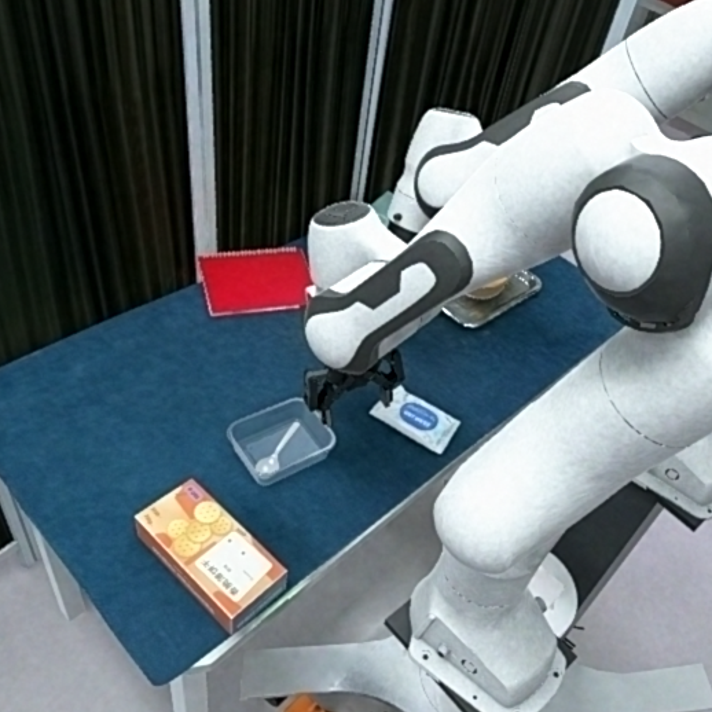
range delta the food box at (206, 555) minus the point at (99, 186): -12.8 in
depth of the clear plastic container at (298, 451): 45.5 in
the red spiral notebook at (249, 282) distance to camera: 55.9 in
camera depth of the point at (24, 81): 42.8 in
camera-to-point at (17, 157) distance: 45.2 in
